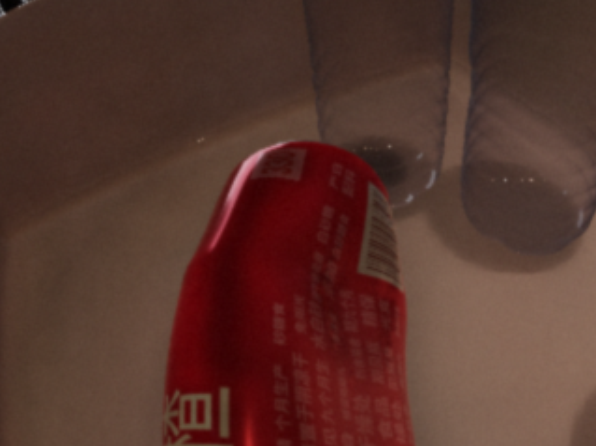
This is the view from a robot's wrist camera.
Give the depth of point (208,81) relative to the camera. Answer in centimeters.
23.1 centimeters

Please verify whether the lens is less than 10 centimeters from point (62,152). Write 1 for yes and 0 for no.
0

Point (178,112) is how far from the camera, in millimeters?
233 millimeters

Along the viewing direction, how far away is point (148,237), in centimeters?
19.7 centimeters

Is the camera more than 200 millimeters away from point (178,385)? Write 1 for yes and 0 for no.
0

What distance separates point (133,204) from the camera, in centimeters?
21.6 centimeters

